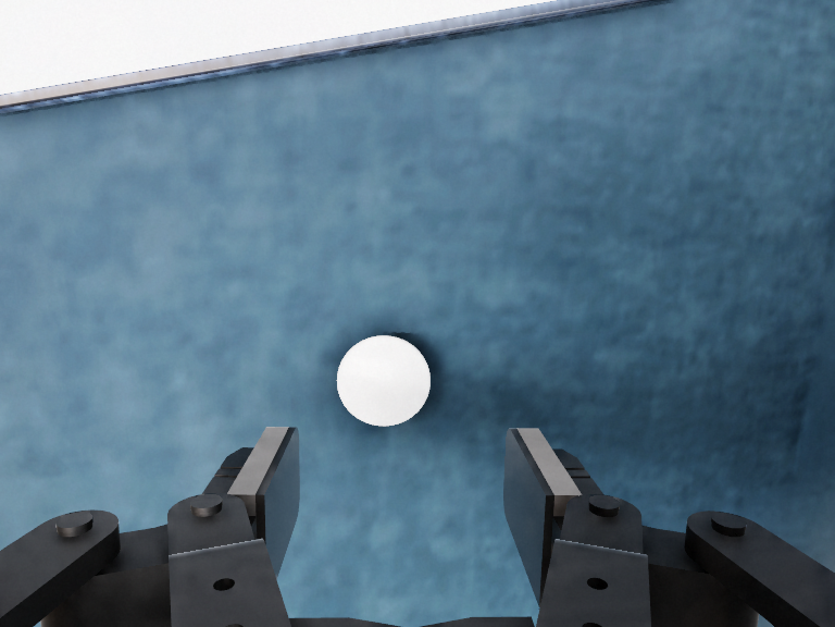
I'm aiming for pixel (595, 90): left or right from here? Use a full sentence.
Horizontally, pixel (595, 90) is offset from the gripper to the right.
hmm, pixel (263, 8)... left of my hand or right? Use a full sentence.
From the hand's current position, pixel (263, 8) is to the left.
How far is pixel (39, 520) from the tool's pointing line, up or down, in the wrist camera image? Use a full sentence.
To line the gripper up with pixel (39, 520) in its own frame, it must move 1.7 inches down.
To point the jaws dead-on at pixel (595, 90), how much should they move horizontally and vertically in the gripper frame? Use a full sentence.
The in-plane displacement from the gripper axis to pixel (595, 90) amounts to 2.3 inches right and 3.7 inches up.
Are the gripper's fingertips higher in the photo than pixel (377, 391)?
No.
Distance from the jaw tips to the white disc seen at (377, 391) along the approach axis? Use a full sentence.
To be level with the white disc seen at (377, 391), the gripper must still advance 1.9 inches.
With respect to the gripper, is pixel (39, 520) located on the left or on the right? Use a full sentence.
For alignment with pixel (39, 520), the direction of travel is left.
